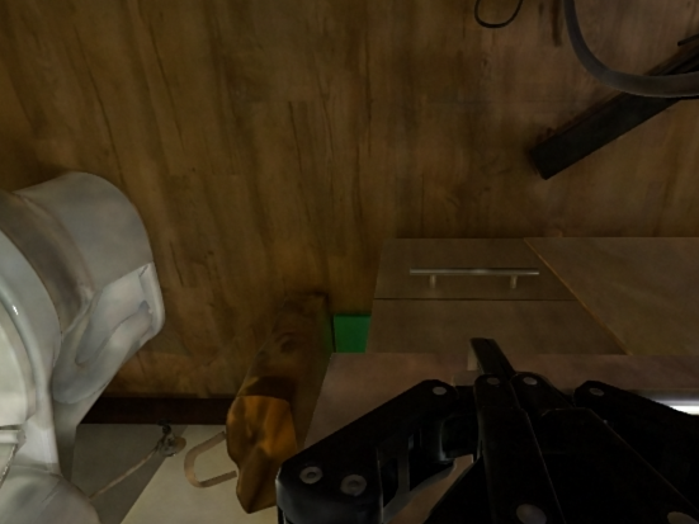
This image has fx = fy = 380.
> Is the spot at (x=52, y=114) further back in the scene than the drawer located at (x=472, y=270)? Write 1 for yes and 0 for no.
1
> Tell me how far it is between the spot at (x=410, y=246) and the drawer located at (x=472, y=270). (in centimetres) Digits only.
21.9
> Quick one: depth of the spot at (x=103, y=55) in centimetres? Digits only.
86.1
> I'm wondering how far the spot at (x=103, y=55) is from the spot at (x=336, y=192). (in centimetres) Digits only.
53.9
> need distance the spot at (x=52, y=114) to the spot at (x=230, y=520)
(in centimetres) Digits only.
96.0
